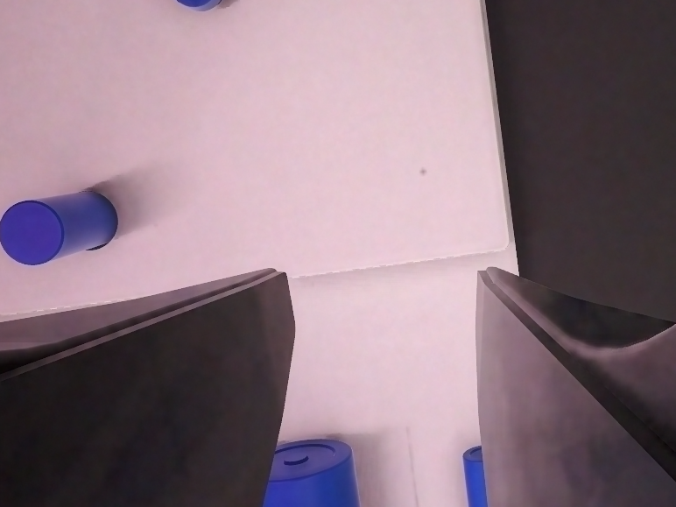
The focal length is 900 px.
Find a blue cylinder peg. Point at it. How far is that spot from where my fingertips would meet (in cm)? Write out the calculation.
Where the fingertips would meet: pixel (384, 296), depth ≈ 11.7 cm
Blue cylinder peg: pixel (66, 221), depth ≈ 22.4 cm
Forward = object depth − fingertip depth = 22.4 − 11.7 = 10.7 cm
Right of the fingertips ≈ -8.6 cm
Down from the fingertips ≈ -0.9 cm
Total distance = √(forward² + right² + down²) = √(10.7² + (-8.6)² + (-0.9)²) = 13.8 cm
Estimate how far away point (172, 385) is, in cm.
7.0
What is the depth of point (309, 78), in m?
0.253
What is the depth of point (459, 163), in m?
0.256
